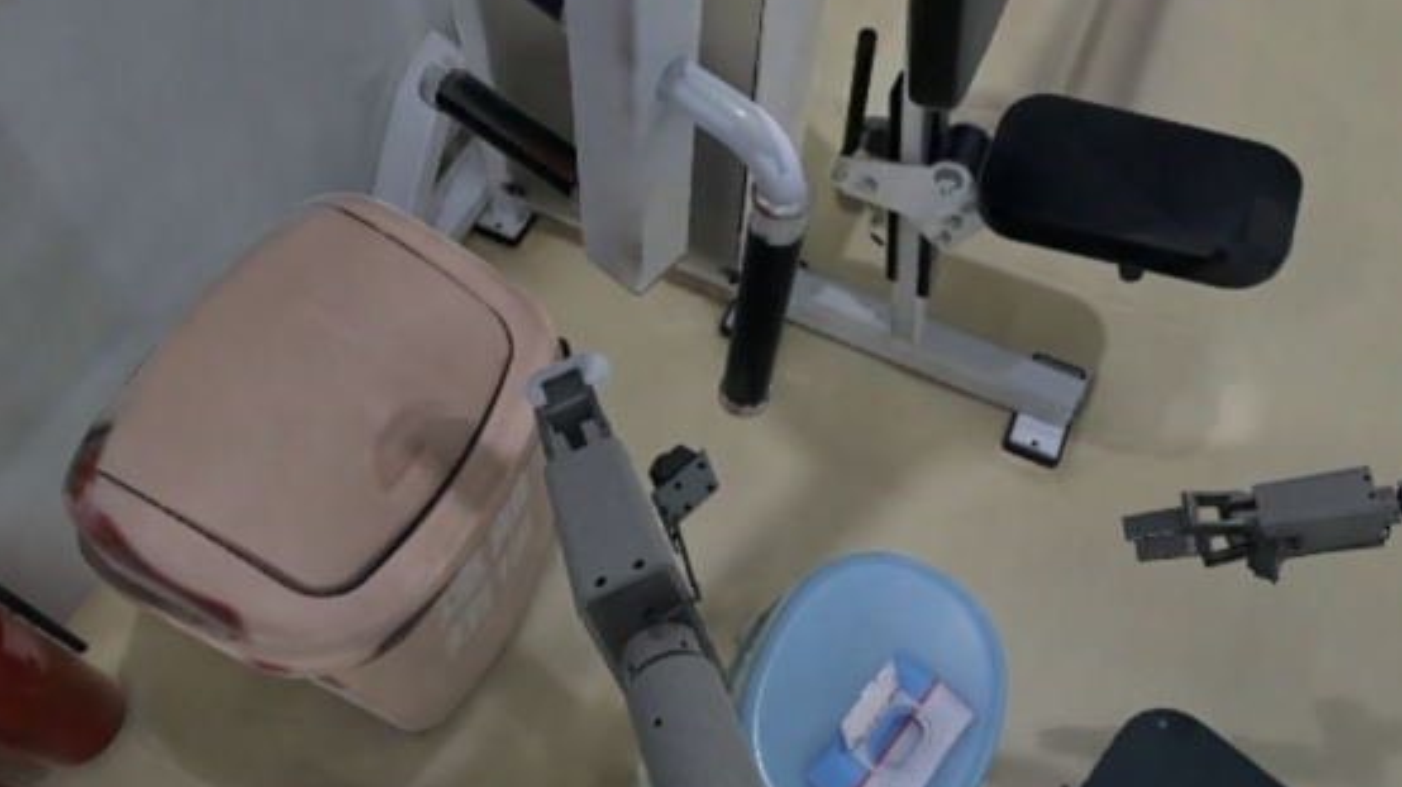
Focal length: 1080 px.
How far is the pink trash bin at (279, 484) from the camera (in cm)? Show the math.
Real size: about 47.5 cm
Edge pixels: (231, 654), (456, 243)
Apparent size = sqrt((456 - 231)^2 + (654 - 243)^2) = 469 px
Depth = focal length * real size / apparent size = 1080 * 47.5 / 469 = 109.4 cm
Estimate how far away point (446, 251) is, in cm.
118.8
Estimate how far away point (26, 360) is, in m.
1.320
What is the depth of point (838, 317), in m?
1.820
